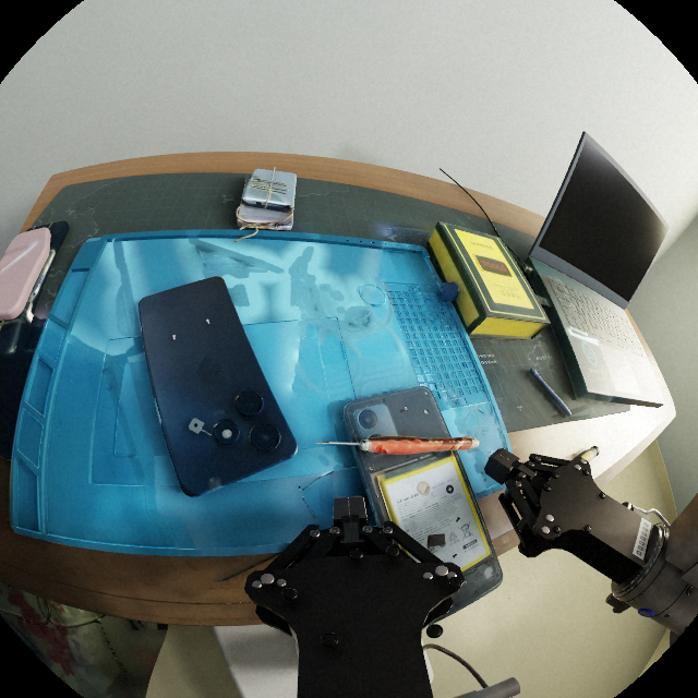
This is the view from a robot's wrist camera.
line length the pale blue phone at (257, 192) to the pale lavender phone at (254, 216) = 0.039 metres
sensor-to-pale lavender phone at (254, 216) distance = 0.292 metres
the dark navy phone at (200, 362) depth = 0.195 metres
